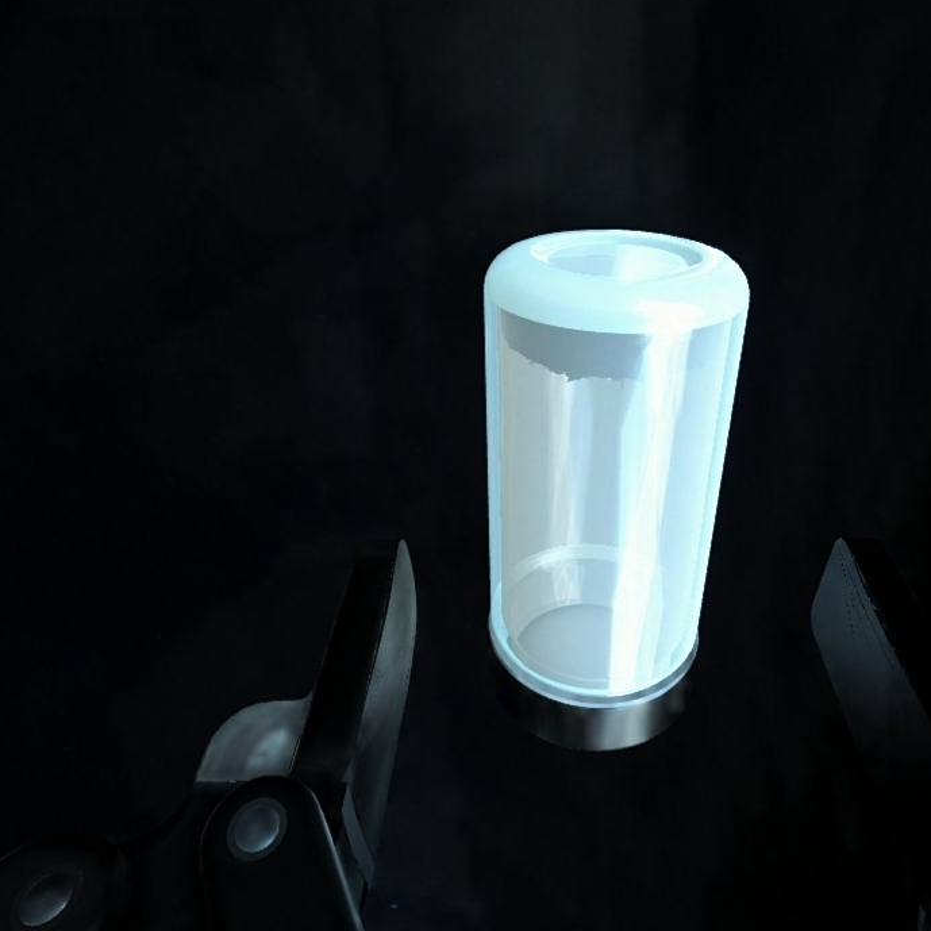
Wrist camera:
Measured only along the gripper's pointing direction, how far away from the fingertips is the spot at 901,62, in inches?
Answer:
approx. 1.9 in
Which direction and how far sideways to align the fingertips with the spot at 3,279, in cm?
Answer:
11.6 cm to the left
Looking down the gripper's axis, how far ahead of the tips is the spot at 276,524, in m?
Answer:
approx. 0.031 m
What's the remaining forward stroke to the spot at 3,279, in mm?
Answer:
approx. 39 mm
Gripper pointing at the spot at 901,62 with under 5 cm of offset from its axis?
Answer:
nope
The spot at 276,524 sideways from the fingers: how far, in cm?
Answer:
7.4 cm to the left
